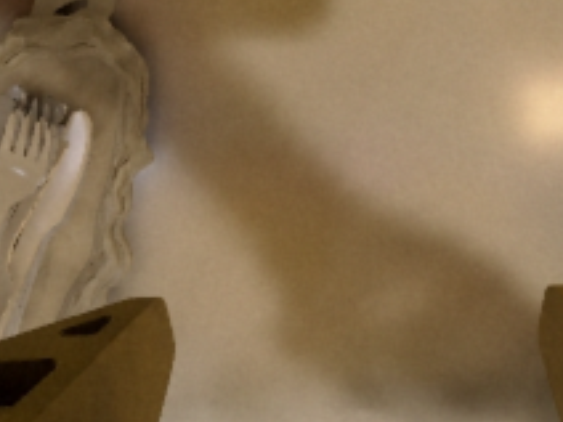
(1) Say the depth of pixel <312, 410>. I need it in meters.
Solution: 0.372 meters
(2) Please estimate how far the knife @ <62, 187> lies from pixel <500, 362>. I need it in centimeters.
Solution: 27.7 centimeters
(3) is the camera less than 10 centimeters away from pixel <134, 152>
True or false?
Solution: false
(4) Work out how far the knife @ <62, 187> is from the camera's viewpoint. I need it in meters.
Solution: 0.320 meters
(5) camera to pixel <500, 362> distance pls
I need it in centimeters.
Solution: 33.1 centimeters
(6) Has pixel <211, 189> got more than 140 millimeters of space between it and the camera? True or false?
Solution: true
